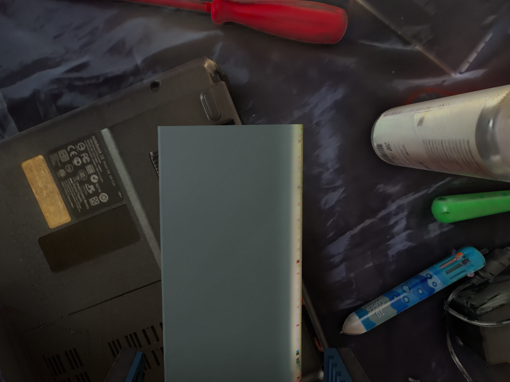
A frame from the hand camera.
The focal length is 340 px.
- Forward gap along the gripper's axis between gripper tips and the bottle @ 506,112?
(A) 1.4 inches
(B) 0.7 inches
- (A)
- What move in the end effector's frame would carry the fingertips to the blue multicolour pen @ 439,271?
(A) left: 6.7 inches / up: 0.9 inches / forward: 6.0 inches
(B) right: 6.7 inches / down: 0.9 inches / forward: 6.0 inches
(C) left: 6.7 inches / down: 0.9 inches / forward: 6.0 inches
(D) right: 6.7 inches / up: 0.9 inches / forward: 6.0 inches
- (B)
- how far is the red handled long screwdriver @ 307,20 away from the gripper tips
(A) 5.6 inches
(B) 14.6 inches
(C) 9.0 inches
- (C)
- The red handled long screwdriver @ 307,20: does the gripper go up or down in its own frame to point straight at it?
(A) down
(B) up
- (B)
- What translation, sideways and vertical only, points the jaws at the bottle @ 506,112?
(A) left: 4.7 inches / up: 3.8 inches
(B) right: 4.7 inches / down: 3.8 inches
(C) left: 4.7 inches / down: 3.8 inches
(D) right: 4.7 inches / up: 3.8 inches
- (D)
